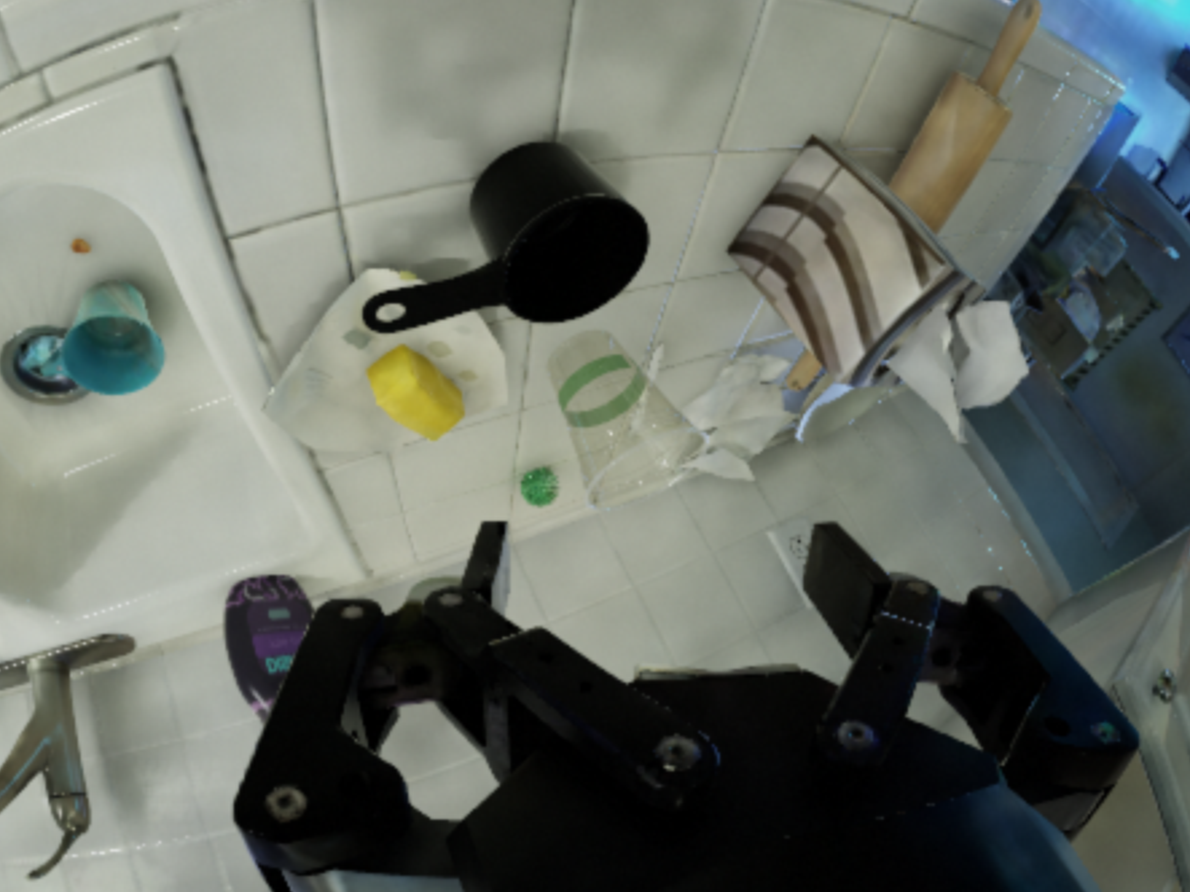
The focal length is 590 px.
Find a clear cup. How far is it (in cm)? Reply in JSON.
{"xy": [629, 409], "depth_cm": 37.4}
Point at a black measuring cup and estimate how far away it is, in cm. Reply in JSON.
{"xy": [584, 256], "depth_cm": 31.2}
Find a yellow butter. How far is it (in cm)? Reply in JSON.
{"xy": [417, 404], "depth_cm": 35.6}
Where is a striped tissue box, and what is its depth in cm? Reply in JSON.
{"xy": [890, 261], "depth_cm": 30.2}
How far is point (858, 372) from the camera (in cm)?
34.2
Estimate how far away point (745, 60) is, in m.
0.267
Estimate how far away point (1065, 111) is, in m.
0.398
